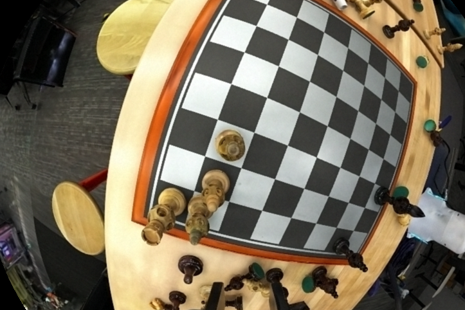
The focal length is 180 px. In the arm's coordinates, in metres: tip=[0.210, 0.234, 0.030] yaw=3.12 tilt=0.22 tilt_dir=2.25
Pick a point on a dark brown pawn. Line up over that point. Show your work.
Dark brown pawn: at (192, 268)
Going straight down, the gripper lands at: (234, 223)
Error right in the image ≈ -0.059 m
Error up in the image ≈ -0.073 m
Image right, in the arm's axes = (cos(yaw), sin(yaw)) = (cos(3.12), sin(3.12)) = (-1.000, 0.022)
Image up, in the arm's axes = (-sin(yaw), cos(yaw)) = (-0.022, -1.000)
Move = error right × image right + error up × image up = -0.059 × (-1.000, 0.022) + (-0.073) × (-0.022, -1.000) = (0.061, 0.072) m
Target = tip + move = (0.210, 0.234) + (0.061, 0.072) = (0.271, 0.306) m
Distance to move = √(0.061² + 0.072²) = 0.094 m
Lined up already (within 0.02 m)? 0.094 ≥ 0.02, so no
